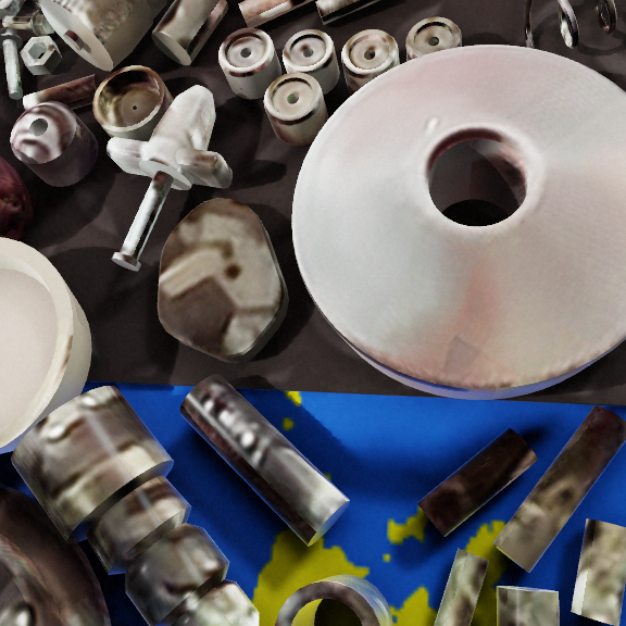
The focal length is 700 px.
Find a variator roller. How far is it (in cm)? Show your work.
Pixel: (293, 91)
Endpoints: (285, 73), (306, 144)
Size in the image = sqrt((306 - 285)^2 + (144 - 73)^2) = 74 px
Physical size ≈ 2.5 cm
Depth = focal length * physical size / size in the image = 700 * 2.5 / 74 = 23.6 cm
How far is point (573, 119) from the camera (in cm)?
19.9
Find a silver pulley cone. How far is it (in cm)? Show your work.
Pixel: (498, 125)
Endpoints: (389, 70), (586, 366)
Size in the image = sqrt((586 - 389)^2 + (366 - 70)^2) = 356 px
Physical size ≈ 10.9 cm
Depth = focal length * physical size / size in the image = 700 * 10.9 / 356 = 21.4 cm
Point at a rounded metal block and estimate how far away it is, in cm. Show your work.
Pixel: (214, 315)
Endpoints: (194, 348), (255, 213)
Size in the image = sqrt((255 - 194)^2 + (348 - 213)^2) = 148 px
Physical size ≈ 5.0 cm
Depth = focal length * physical size / size in the image = 700 * 5.0 / 148 = 23.6 cm
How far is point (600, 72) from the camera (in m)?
0.237
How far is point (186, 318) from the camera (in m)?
0.232
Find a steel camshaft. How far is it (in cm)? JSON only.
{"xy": [113, 465], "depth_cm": 19.6}
